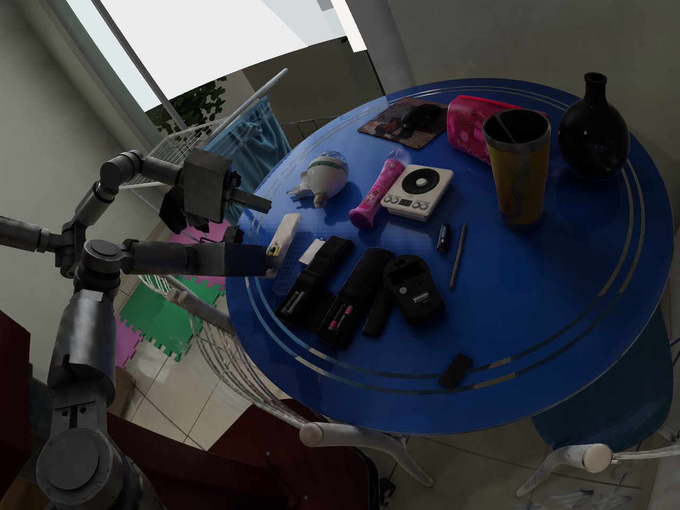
estimated depth of the white toy stove seen at (418, 182): 0.597 m
estimated depth of the yellow tumbler seen at (517, 137): 0.438 m
estimated depth of the chair seen at (328, 434): 0.327 m
